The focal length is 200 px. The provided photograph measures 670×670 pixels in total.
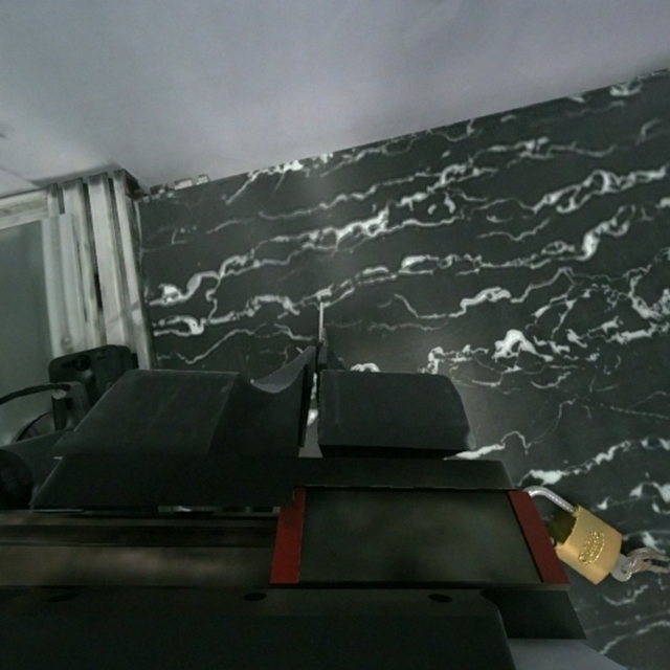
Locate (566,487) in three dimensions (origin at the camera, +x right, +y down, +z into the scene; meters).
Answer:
(0.216, 0.142, 0.191)

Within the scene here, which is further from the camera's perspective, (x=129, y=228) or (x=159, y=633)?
(x=129, y=228)

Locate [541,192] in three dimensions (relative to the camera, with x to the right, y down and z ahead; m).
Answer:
(0.228, -0.157, 0.225)

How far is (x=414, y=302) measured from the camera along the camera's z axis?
213 mm

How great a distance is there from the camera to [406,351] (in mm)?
207

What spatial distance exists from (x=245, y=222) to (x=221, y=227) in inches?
1.07

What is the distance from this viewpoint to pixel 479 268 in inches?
8.50

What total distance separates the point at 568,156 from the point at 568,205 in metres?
0.060

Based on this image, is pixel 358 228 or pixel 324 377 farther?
pixel 358 228

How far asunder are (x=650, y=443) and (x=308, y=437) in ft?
1.067

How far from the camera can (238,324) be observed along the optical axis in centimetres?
21.3

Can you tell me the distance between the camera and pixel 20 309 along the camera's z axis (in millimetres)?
219

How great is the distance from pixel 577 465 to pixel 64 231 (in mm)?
583

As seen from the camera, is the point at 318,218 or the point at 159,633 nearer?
the point at 159,633

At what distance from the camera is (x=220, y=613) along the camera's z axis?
0.73 inches

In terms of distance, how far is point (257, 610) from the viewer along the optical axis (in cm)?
1.9

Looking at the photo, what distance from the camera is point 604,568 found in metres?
0.169

